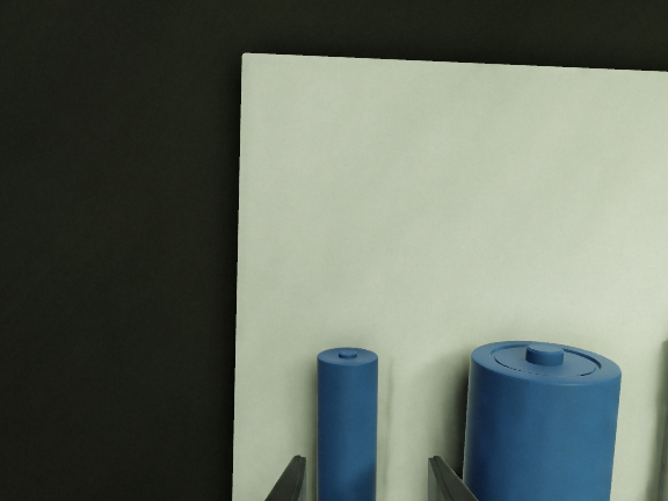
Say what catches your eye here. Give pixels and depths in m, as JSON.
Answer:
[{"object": "thin blue cylinder", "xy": [349, 447], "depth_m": 0.171}]

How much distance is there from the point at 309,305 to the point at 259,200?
0.094 ft

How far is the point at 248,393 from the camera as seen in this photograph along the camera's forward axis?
0.18m

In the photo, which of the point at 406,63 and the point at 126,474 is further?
the point at 126,474

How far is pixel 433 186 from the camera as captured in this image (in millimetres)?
177

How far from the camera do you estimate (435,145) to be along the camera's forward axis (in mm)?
176

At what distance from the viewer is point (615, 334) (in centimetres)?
18.3

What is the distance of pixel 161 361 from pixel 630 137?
0.13 metres

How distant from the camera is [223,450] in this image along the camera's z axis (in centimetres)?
19.4

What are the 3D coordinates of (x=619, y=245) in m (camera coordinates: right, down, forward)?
(0.070, -0.001, 0.179)

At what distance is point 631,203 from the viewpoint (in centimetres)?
17.8

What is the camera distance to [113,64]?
17.9 centimetres

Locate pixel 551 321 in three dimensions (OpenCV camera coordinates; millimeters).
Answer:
(54, 18, 182)

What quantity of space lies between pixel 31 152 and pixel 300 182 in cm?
6.8

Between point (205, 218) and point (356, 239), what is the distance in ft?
0.13

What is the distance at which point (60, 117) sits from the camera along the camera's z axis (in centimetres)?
18.1
